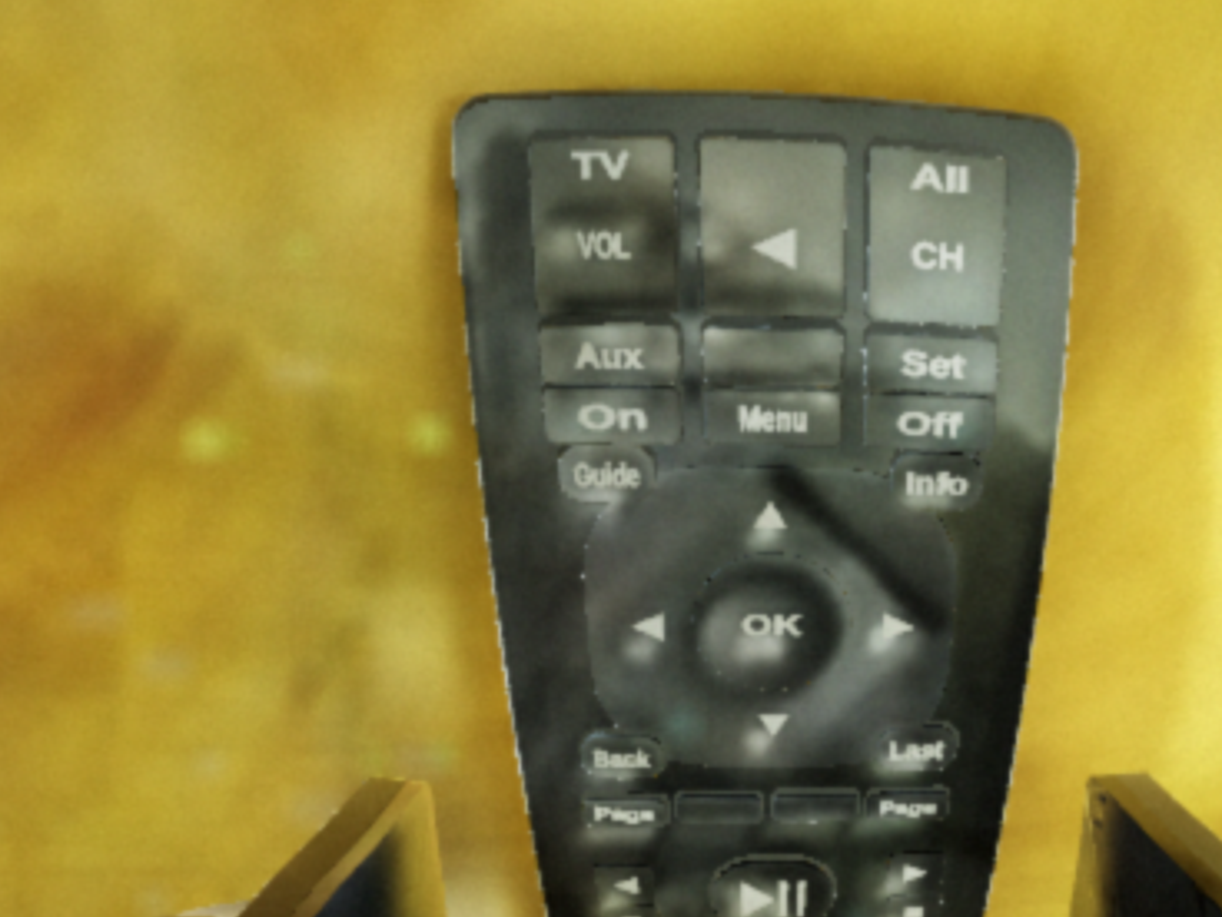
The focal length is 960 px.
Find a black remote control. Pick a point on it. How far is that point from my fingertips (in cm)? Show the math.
Where the fingertips would meet: at (757, 833), depth ≈ 11.4 cm
Black remote control: at (742, 848), depth ≈ 11.0 cm
Forward = object depth - fingertip depth = 11.0 - 11.4 = -0.4 cm
Right of the fingertips ≈ -0.2 cm
Down from the fingertips ≈ 0.1 cm
Straight-line distance = √(forward² + right² + down²) = √((-0.4)² + (-0.2)² + 0.1²) = 0.5 cm
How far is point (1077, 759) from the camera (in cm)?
13.9
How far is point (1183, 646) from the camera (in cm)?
12.8
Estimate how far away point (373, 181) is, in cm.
8.8
